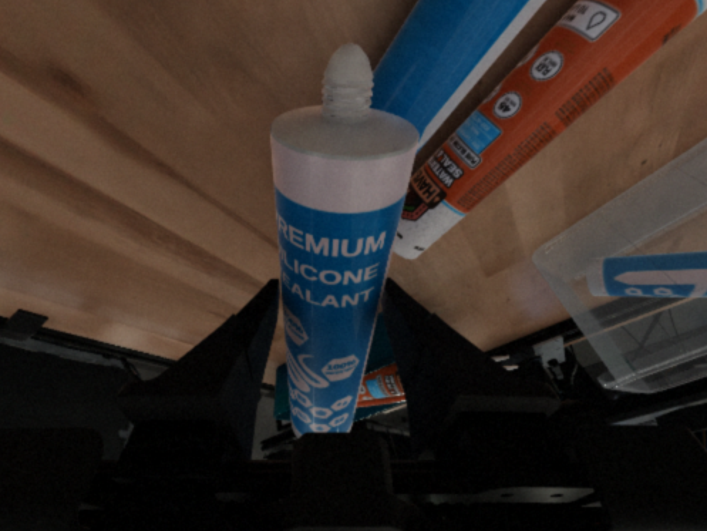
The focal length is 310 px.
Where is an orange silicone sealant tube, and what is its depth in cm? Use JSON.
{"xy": [592, 49], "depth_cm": 15.7}
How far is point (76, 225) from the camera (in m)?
0.224
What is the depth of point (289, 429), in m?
0.776
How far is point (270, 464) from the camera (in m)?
0.091
